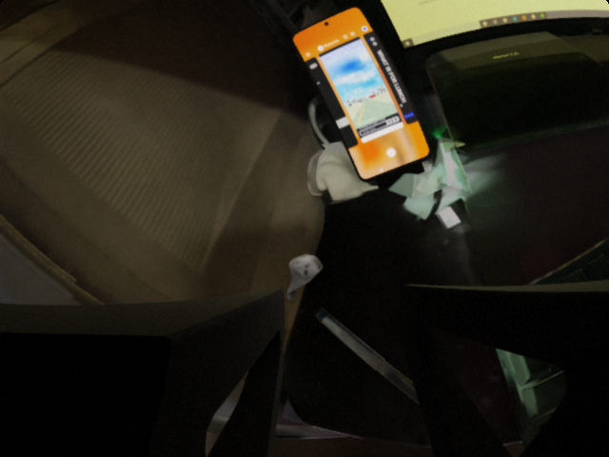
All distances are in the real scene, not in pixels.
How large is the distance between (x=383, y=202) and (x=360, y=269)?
74mm

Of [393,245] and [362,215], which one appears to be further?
[362,215]

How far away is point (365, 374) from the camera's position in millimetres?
152

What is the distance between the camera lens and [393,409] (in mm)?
126

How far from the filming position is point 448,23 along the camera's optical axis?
178 mm

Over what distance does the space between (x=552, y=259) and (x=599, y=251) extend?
0.124ft

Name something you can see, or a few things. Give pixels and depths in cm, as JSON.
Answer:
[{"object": "black panel", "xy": [484, 77], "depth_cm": 14.1}, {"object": "pale green paper", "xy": [444, 167], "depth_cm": 20.8}, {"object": "small white block", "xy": [449, 215], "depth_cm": 18.5}, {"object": "phone", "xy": [385, 117], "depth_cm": 22.4}, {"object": "long flat rod", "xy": [359, 344], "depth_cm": 16.0}]

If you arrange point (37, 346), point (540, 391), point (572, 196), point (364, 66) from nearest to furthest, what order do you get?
point (37, 346)
point (540, 391)
point (572, 196)
point (364, 66)

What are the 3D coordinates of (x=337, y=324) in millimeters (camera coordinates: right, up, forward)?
(24, -69, 180)

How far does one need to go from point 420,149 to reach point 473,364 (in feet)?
0.63

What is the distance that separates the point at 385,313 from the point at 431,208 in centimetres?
9.8

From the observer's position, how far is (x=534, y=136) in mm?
165

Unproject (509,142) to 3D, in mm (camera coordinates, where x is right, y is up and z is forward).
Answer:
(191, 80, 181)

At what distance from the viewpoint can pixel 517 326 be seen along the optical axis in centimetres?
2.8

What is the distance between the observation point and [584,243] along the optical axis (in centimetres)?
10.3

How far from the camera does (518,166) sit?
0.17 m

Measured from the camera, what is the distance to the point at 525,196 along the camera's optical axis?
0.15 meters
